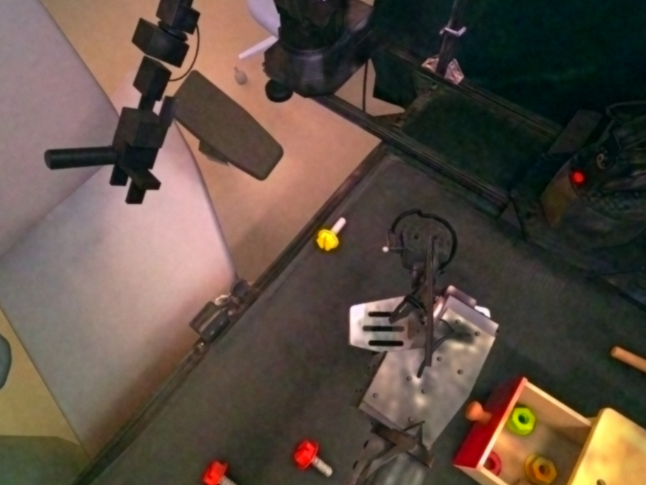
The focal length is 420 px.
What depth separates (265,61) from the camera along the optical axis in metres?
0.79

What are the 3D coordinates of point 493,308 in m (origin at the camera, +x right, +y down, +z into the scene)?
(0.241, 0.095, 0.600)

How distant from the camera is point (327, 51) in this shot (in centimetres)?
72.3

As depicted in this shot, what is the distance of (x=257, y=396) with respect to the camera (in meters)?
0.55

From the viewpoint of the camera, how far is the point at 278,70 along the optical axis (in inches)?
30.47

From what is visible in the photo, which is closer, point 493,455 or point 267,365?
point 493,455

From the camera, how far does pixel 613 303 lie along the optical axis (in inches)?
23.61

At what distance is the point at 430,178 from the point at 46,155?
548 millimetres

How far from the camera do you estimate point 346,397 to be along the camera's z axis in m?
0.55

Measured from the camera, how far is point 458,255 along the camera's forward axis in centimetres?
63.6

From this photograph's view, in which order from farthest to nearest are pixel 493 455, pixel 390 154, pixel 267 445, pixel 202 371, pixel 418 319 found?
1. pixel 390 154
2. pixel 202 371
3. pixel 267 445
4. pixel 493 455
5. pixel 418 319

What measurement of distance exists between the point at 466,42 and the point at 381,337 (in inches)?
21.85

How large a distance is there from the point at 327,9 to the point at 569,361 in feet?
2.03

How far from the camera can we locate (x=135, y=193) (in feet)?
1.88

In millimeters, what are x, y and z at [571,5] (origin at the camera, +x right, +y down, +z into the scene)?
(333, -317, 581)

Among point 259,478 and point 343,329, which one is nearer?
point 259,478

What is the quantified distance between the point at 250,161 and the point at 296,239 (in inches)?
8.26
